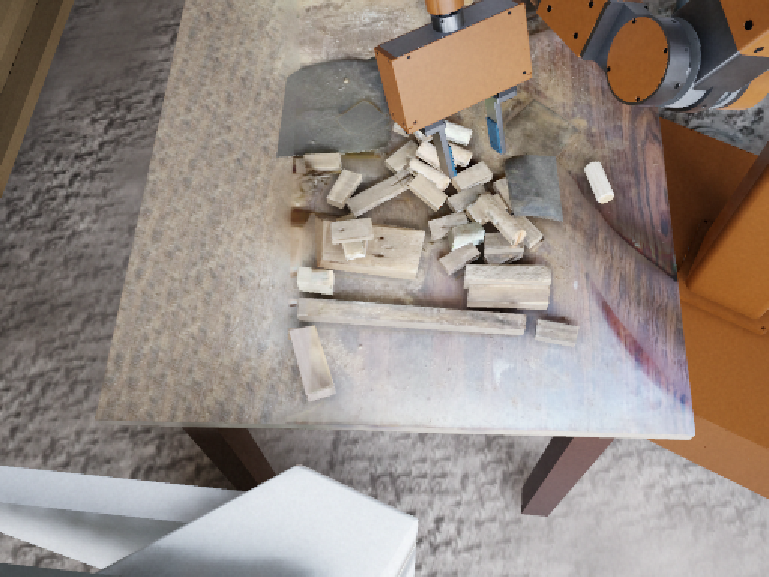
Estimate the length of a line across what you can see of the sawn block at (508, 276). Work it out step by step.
Real size ≈ 9.9 cm
Opposite edges: (464, 276), (551, 276)
Size in the image = 551 - 464 = 87 px
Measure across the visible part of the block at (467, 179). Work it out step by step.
Real size ≈ 5.0 cm
Opposite edges: (453, 187), (489, 169)
Size in the image = √((489 - 453)² + (187 - 169)²) = 40 px
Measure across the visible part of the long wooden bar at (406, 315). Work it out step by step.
Real size ≈ 25.8 cm
Opposite edges: (297, 308), (525, 324)
Size in the image = √((525 - 297)² + (324 - 308)²) = 229 px
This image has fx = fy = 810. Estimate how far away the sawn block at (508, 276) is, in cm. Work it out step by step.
Depth = focal length × real size / size in the image = 810 × 9.9 / 87 = 92.2 cm
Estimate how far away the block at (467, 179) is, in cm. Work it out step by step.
Depth = focal length × real size / size in the image = 810 × 5.0 / 40 = 101.2 cm
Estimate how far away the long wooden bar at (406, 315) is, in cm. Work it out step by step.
Depth = focal length × real size / size in the image = 810 × 25.8 / 229 = 91.3 cm
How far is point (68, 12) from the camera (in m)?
2.128
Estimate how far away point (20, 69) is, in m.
1.914
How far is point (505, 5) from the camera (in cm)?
84.1
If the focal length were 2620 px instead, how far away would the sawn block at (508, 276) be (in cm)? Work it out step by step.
Depth = focal length × real size / size in the image = 2620 × 9.9 / 87 = 298.1 cm
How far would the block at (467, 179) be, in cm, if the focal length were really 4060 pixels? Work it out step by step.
Depth = focal length × real size / size in the image = 4060 × 5.0 / 40 = 507.5 cm
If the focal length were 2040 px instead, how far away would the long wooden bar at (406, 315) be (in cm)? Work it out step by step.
Depth = focal length × real size / size in the image = 2040 × 25.8 / 229 = 229.8 cm
